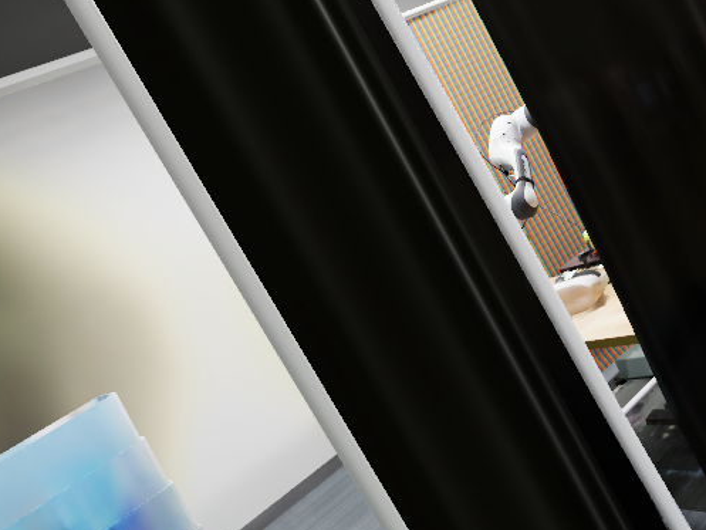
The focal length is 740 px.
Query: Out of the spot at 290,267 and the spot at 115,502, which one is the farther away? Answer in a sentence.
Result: The spot at 115,502 is further.
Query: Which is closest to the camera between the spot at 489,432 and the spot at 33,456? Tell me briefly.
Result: Looks like the spot at 489,432.
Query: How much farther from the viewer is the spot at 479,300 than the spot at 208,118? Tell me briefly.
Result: Something like 1.4 feet.
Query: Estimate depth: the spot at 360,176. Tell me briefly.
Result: Looks like 4.3 feet.
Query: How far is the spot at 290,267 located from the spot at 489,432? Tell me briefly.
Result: 1.7 feet or so.
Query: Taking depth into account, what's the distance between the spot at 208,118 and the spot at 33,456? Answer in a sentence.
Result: They're about 7.6 feet apart.
